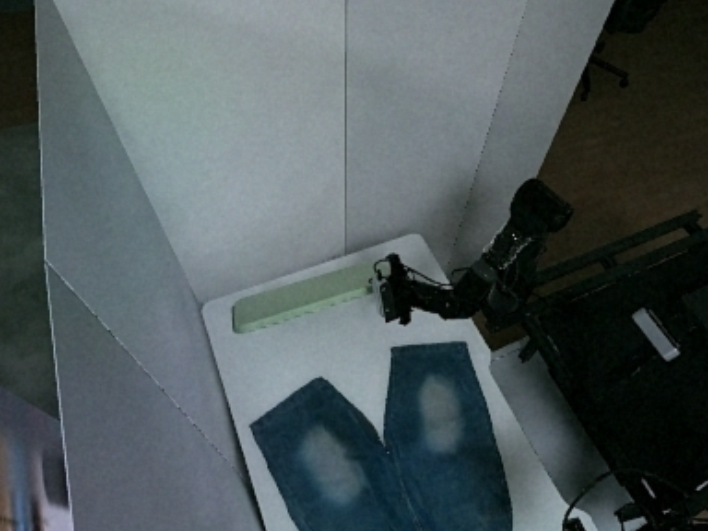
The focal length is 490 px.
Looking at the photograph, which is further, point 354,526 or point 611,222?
point 611,222

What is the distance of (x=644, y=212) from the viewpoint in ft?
7.730

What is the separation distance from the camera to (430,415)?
111.5 cm

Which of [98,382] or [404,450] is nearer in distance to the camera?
[98,382]

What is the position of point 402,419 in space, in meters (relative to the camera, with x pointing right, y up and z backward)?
(0.114, -0.343, -1.112)

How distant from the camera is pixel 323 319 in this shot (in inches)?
49.39

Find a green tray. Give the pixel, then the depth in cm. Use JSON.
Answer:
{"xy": [262, 308], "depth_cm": 111.9}

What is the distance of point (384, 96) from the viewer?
40.46 inches

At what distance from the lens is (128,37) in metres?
0.727

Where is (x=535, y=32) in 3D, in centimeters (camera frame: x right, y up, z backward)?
(41.5, 53.6, -105.5)

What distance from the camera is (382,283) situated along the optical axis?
95.7cm

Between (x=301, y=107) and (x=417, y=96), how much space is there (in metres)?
0.267

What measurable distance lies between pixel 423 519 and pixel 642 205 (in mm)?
2116

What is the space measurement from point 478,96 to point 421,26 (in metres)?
0.277

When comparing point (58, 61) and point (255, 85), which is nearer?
point (58, 61)

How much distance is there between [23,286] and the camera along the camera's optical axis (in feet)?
6.924

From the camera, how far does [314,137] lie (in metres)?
1.037

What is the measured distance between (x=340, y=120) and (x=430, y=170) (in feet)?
1.144
